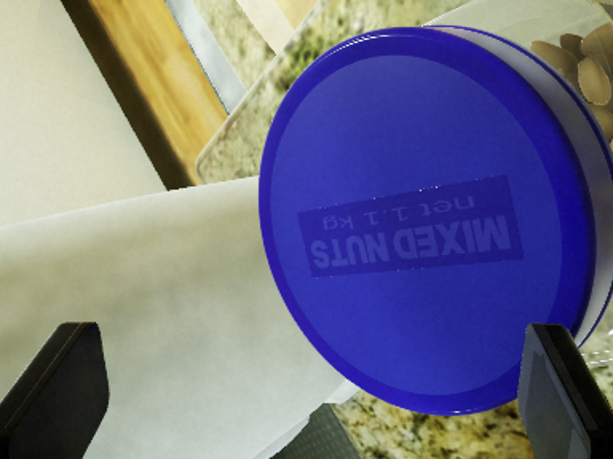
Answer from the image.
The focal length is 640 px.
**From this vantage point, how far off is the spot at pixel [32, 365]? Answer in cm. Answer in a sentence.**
From the viewpoint of this photo, the spot at pixel [32, 365] is 11.5 centimeters away.

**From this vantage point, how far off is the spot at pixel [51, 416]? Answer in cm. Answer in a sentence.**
From the viewpoint of this photo, the spot at pixel [51, 416] is 11.1 centimeters away.

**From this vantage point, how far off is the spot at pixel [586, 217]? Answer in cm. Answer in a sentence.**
From the viewpoint of this photo, the spot at pixel [586, 217] is 14.4 centimeters away.

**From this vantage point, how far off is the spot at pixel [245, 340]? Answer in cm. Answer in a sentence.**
From the viewpoint of this photo, the spot at pixel [245, 340] is 32.1 centimeters away.

